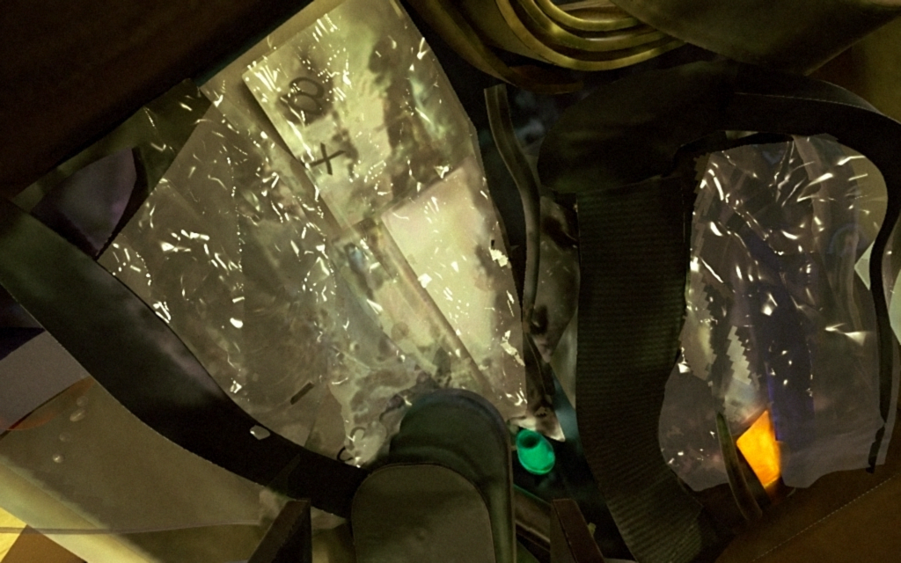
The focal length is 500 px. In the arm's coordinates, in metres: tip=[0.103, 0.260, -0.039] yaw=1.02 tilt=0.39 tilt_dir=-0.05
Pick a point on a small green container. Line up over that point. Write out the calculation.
Small green container: at (531, 445)
Spot straight below the gripper: (426, 486)
Offset right in the picture ~ 0.051 m
Offset up in the picture ~ -0.022 m (measured in the arm's xy plane; from this camera angle, the point appears above the landing spot)
Picture right, in the arm's axes = (cos(yaw), sin(yaw)) = (cos(1.02), sin(1.02)) = (0.523, 0.852)
Picture up, in the arm's axes = (-sin(yaw), cos(yaw)) = (-0.852, 0.523)
Move = offset right * picture right + offset up * picture up = 0.051 * (0.523, 0.852) + (-0.022) * (-0.852, 0.523) = (0.045, 0.032) m
Target = tip + move = (0.103, 0.260) + (0.045, 0.032) = (0.148, 0.292) m
Distance to move = sqrt(0.045**2 + 0.032**2) = 0.055 m
Lined up already (within 0.02 m)? 0.055 >= 0.02, so no
